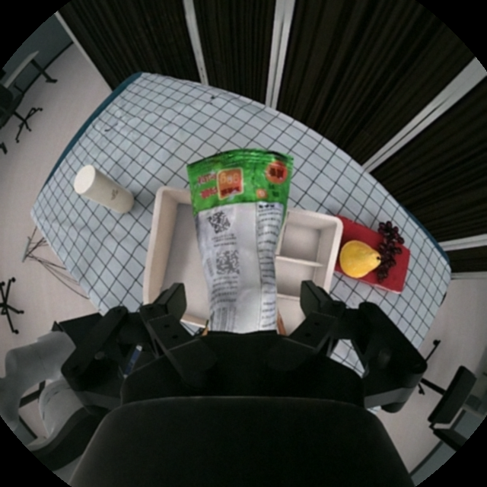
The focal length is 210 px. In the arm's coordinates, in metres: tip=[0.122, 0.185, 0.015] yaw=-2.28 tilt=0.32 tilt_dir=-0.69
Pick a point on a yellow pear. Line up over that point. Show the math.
Yellow pear: at (356, 255)
Going straight down, the gripper lands at: (243, 289)
Gap right in the picture ≈ 0.205 m
Gap up in the picture ≈ 0.031 m
Picture right, in the arm's axes = (cos(yaw), sin(yaw)) = (cos(-2.28), sin(-2.28)) = (-0.651, -0.759)
Picture up, in the arm's axes = (-sin(yaw), cos(yaw)) = (0.759, -0.651)
Move = gap right · picture right + gap up · picture up = 0.205 · (-0.651, -0.759) + 0.031 · (0.759, -0.651) = (-0.110, -0.176) m
Target = tip + move = (0.122, 0.185) + (-0.110, -0.176) = (0.012, 0.009) m
Length of the move = √((-0.110)² + (-0.176)²) = 0.208 m
Lined up already (within 0.02 m)? 0.208 ≥ 0.02, so no
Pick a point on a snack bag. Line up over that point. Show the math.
Snack bag: at (256, 179)
Going straight down, the gripper lands at: (243, 289)
Gap right in the picture ≈ 0.015 m
Gap up in the picture ≈ 0.098 m
Picture right, in the arm's axes = (cos(yaw), sin(yaw)) = (cos(-2.28), sin(-2.28)) = (-0.651, -0.759)
Picture up, in the arm's axes = (-sin(yaw), cos(yaw)) = (0.759, -0.651)
Move = gap right · picture right + gap up · picture up = 0.015 · (-0.651, -0.759) + 0.098 · (0.759, -0.651) = (0.065, -0.075) m
Target = tip + move = (0.122, 0.185) + (0.065, -0.075) = (0.187, 0.110) m
Length of the move = √(0.065² + (-0.075)²) = 0.099 m
Lined up already (within 0.02 m)? 0.099 ≥ 0.02, so no
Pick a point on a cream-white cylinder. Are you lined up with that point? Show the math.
Cream-white cylinder: at (103, 190)
Going straight down, the gripper lands at: (243, 289)
Gap right in the picture ≈ -0.285 m
Gap up in the picture ≈ 0.172 m
Picture right, in the arm's axes = (cos(yaw), sin(yaw)) = (cos(-2.28), sin(-2.28)) = (-0.651, -0.759)
Picture up, in the arm's axes = (-sin(yaw), cos(yaw)) = (0.759, -0.651)
Move = gap right · picture right + gap up · picture up = -0.285 · (-0.651, -0.759) + 0.172 · (0.759, -0.651) = (0.316, 0.104) m
Target = tip + move = (0.122, 0.185) + (0.316, 0.104) = (0.438, 0.289) m
Length of the move = √(0.316² + 0.104²) = 0.333 m
Lined up (within 0.02 m)? 0.333 ≥ 0.02, so no
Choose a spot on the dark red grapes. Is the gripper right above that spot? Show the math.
Dark red grapes: at (393, 250)
Going straight down, the gripper lands at: (243, 289)
Gap right in the picture ≈ 0.323 m
Gap up in the picture ≈ 0.038 m
Picture right, in the arm's axes = (cos(yaw), sin(yaw)) = (cos(-2.28), sin(-2.28)) = (-0.651, -0.759)
Picture up, in the arm's axes = (-sin(yaw), cos(yaw)) = (0.759, -0.651)
Move = gap right · picture right + gap up · picture up = 0.323 · (-0.651, -0.759) + 0.038 · (0.759, -0.651) = (-0.181, -0.270) m
Target = tip + move = (0.122, 0.185) + (-0.181, -0.270) = (-0.059, -0.085) m
Length of the move = √((-0.181)² + (-0.270)²) = 0.325 m
Lined up (within 0.02 m)? 0.325 ≥ 0.02, so no
